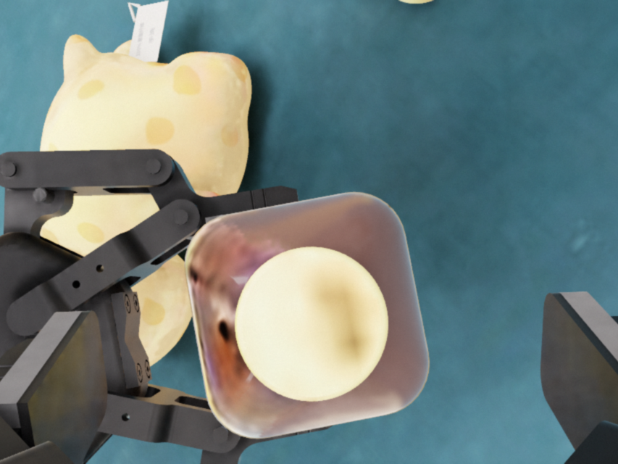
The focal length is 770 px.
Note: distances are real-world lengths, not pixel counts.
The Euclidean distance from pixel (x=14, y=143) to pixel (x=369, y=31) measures 318 mm.
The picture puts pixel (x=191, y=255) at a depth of 195 mm.
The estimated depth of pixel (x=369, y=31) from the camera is 404 mm.
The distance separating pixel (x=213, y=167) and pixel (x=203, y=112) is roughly 30 mm.
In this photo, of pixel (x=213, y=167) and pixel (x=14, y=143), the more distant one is pixel (x=14, y=143).
